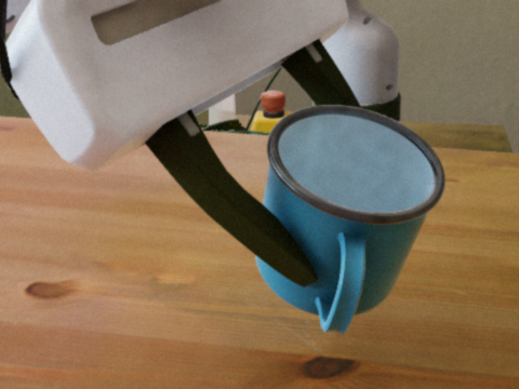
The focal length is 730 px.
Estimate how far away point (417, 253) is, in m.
0.525
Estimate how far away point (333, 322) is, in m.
0.331
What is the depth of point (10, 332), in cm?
42.0
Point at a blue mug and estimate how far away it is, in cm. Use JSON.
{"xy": [364, 163], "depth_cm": 40.8}
